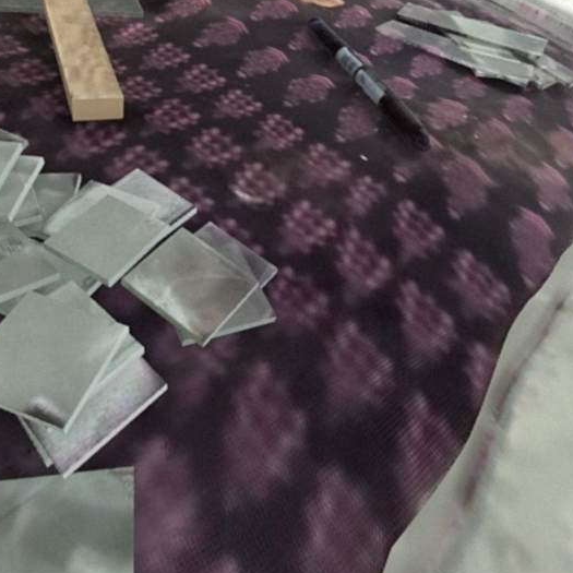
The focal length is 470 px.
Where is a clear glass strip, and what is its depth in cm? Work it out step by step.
Position in the image: (521, 47)
Endpoints: (398, 11), (543, 50)
Apparent size = √((543 − 398)² + (50 − 11)²) = 150 px
Real size ≈ 10.1 cm
Depth = focal length × real size ÷ apparent size = 470 × 10.1 ÷ 150 = 31.6 cm
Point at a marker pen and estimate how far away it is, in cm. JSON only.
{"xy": [349, 59], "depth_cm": 25.3}
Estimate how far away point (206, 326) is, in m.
0.12
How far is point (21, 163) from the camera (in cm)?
15.5
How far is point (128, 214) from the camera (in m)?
0.14
